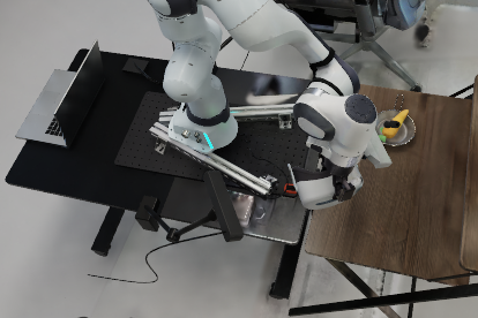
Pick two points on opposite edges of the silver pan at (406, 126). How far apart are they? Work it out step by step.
Real size ≈ 10.5 cm
Opposite edges: (390, 144), (414, 122)
Apparent size = √((414 - 390)² + (144 - 122)²) = 33 px
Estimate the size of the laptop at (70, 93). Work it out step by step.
Real size ≈ 38.5 cm
Opposite edges: (41, 142), (99, 46)
Apparent size = √((99 - 41)² + (142 - 46)²) = 112 px
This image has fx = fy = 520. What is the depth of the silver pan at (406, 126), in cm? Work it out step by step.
Distance = focal length · real size / apparent size = 520 · 10.5 / 33 = 165.5 cm
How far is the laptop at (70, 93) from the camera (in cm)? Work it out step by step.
Distance = focal length · real size / apparent size = 520 · 38.5 / 112 = 178.8 cm
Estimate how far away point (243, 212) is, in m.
1.48
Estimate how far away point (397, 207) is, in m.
1.51
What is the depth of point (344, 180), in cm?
124.5
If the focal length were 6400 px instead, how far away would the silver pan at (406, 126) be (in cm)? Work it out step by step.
Distance = focal length · real size / apparent size = 6400 · 10.5 / 33 = 2036.4 cm
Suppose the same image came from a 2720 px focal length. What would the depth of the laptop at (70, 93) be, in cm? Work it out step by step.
Distance = focal length · real size / apparent size = 2720 · 38.5 / 112 = 935.0 cm
